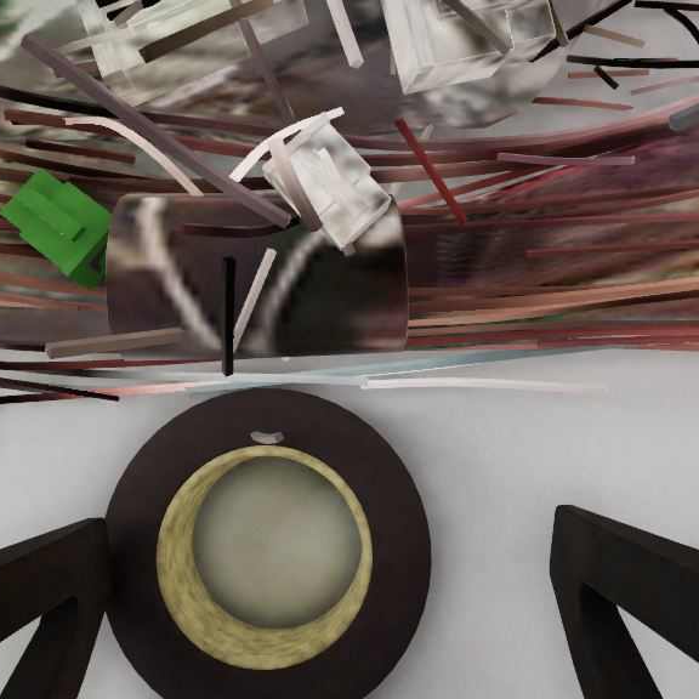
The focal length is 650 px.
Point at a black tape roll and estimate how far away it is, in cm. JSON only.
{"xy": [151, 515], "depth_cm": 12.1}
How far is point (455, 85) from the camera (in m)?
0.14
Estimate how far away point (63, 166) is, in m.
0.14
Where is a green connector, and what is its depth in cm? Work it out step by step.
Location: (64, 211)
Edge pixels: (42, 254), (90, 197)
Apparent span = sqrt((90 - 42)^2 + (254 - 197)^2) = 75 px
Physical span ≈ 1.4 cm
Distance = focal length * physical span / apparent span = 650 * 1.4 / 75 = 12.1 cm
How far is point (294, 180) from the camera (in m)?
0.09
